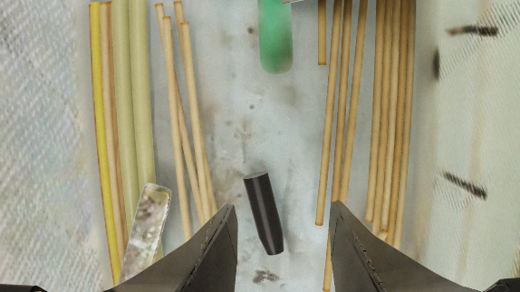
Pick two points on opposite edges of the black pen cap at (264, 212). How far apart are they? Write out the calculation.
Actual size ≈ 3.4 cm
Endpoints: (254, 172), (276, 254)
Size in pixels = √((276 - 254)² + (254 - 172)²) = 85 px
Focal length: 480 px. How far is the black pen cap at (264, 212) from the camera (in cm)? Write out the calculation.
Depth = focal length × actual size / size in pixels = 480 × 3.4 / 85 = 19.2 cm
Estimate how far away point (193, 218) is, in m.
0.201
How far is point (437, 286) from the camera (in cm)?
7.8
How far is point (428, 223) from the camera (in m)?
0.183
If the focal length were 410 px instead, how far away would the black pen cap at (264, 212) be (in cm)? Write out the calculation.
Depth = focal length × actual size / size in pixels = 410 × 3.4 / 85 = 16.4 cm
